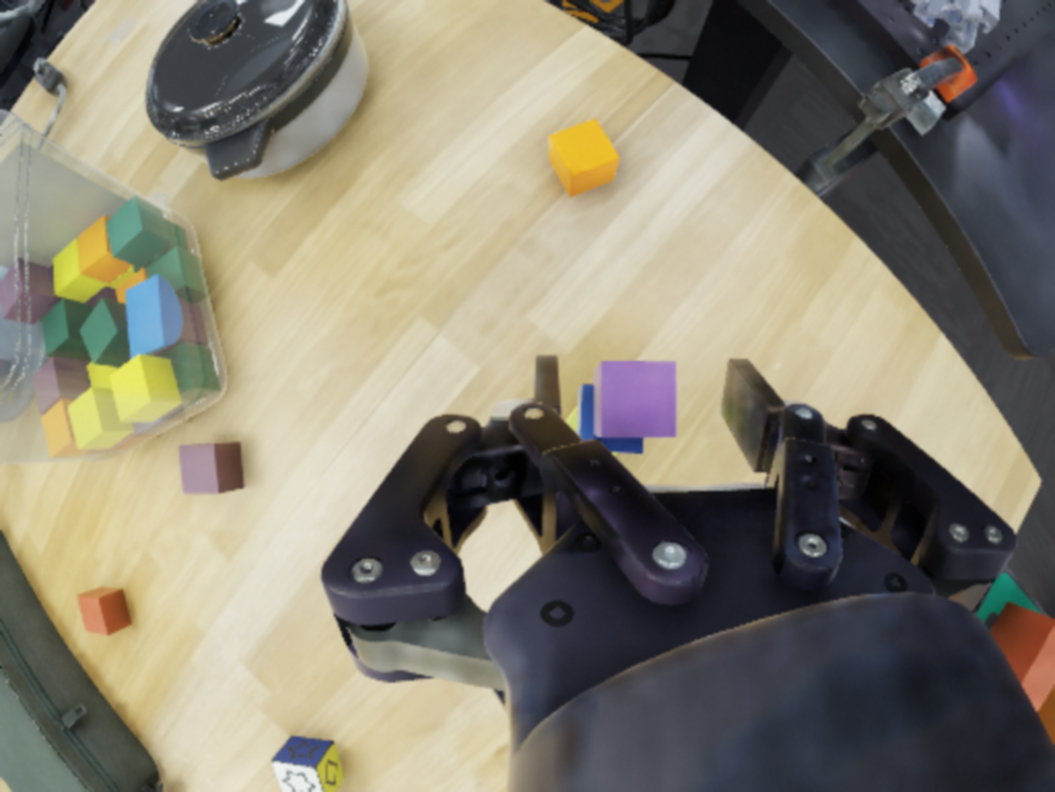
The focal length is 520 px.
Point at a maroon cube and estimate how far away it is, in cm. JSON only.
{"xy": [223, 469], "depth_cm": 23.0}
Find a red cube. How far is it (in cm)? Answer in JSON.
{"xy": [114, 615], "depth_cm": 23.3}
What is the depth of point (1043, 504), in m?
0.920
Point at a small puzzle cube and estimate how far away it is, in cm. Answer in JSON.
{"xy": [295, 755], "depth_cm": 21.9}
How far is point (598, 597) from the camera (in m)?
0.077
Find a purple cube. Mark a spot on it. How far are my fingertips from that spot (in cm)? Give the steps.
Where the fingertips would meet: pixel (641, 377), depth ≈ 17.3 cm
Purple cube: pixel (629, 403), depth ≈ 16.7 cm
Ahead = object depth − fingertip depth = 16.7 − 17.3 = -0.6 cm
Right of the fingertips ≈ -0.6 cm
Down from the fingertips ≈ 0.9 cm
Distance = √(ahead² + right² + down²) = √((-0.6)² + (-0.6)² + 0.9²) = 1.2 cm
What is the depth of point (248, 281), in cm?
25.4
